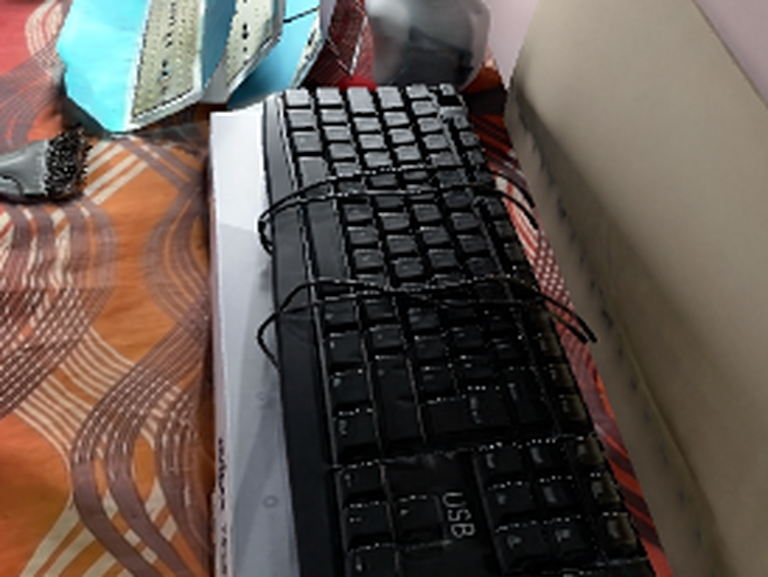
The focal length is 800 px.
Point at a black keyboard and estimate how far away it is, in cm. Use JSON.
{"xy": [486, 443], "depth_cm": 35.7}
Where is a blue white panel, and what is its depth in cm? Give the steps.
Pixel: (127, 57)
Opposite edges: (64, 78), (237, 7)
Size in the image = √((237 - 64)² + (78 - 7)²) = 187 px
Physical size ≈ 13.9 cm
Distance = focal length · physical size / size in the image = 800 · 13.9 / 187 = 59.5 cm
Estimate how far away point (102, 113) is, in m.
0.57
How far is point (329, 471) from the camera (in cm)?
34.1
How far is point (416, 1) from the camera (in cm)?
58.8
